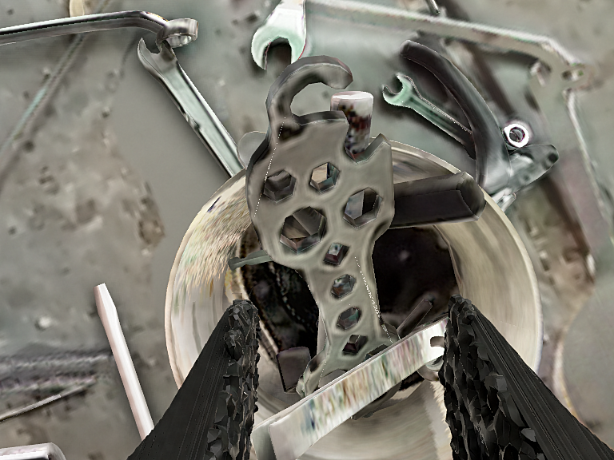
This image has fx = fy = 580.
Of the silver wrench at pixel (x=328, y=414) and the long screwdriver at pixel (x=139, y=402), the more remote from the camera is the long screwdriver.
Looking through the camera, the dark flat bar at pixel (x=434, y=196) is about 191 mm away.
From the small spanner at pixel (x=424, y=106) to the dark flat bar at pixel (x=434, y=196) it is 163 mm.
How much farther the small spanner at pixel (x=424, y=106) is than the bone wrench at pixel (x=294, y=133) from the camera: 176 mm.
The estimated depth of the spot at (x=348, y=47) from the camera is 346 mm.
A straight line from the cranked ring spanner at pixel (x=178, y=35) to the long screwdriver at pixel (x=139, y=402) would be 207 mm long.
